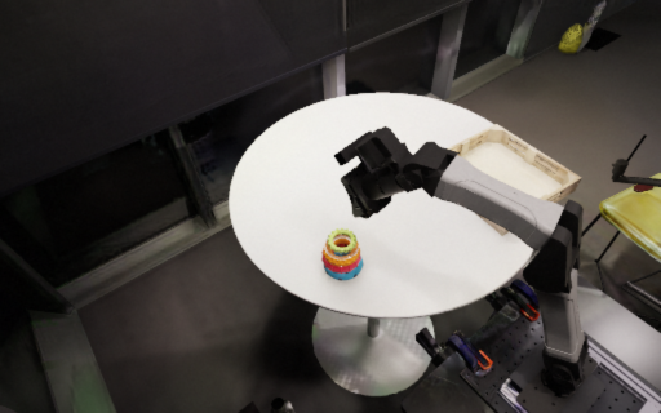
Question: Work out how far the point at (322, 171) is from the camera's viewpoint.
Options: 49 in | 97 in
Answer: 49 in

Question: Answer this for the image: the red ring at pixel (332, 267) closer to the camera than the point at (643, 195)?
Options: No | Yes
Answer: Yes

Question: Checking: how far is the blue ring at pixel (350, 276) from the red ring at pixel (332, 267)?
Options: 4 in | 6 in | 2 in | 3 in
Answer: 2 in

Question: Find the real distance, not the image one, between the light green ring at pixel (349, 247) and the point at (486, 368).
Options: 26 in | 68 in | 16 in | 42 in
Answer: 16 in

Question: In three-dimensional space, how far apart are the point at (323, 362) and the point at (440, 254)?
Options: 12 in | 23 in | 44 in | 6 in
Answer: 44 in

